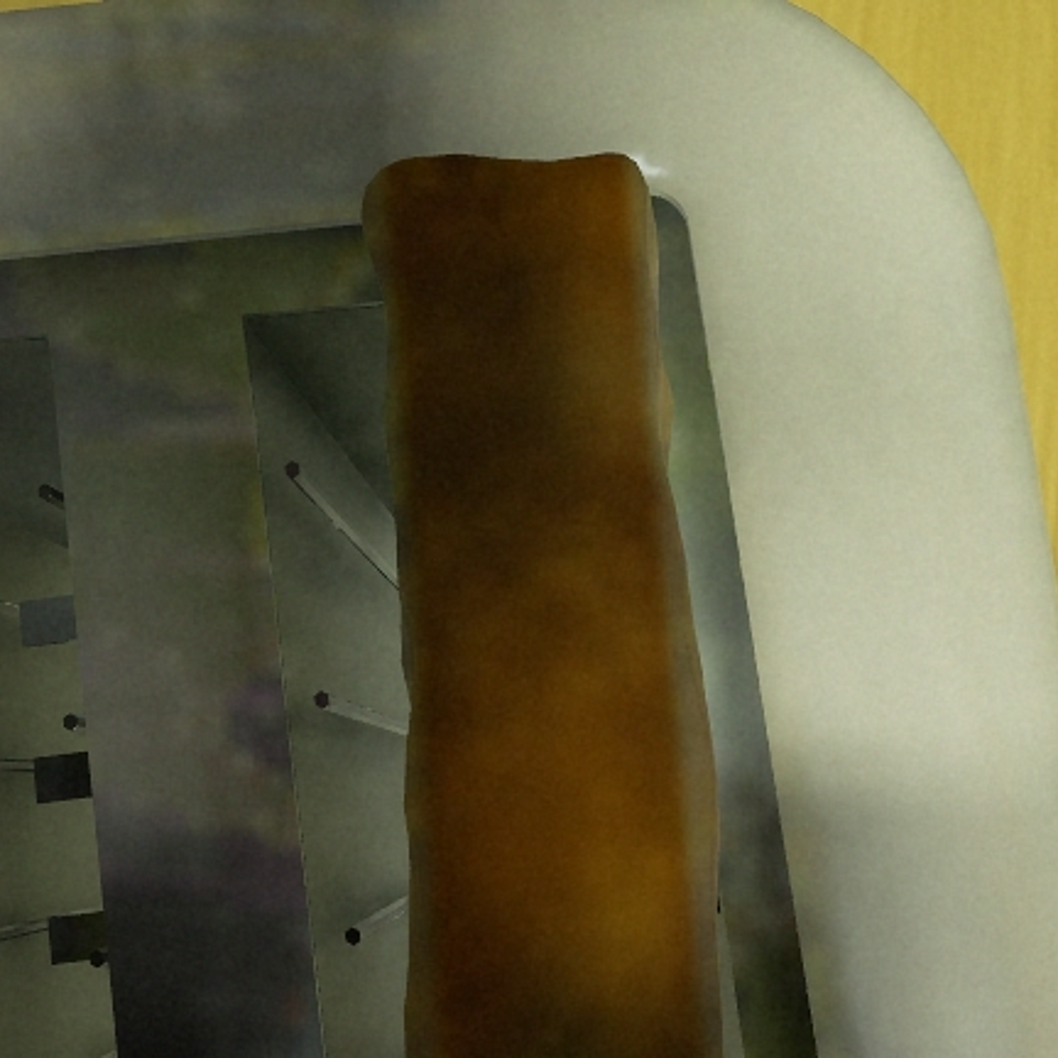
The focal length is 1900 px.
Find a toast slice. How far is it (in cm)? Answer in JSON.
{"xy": [527, 902], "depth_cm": 9.9}
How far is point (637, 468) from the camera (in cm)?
10.4
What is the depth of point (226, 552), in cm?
13.7
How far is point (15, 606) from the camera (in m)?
0.213
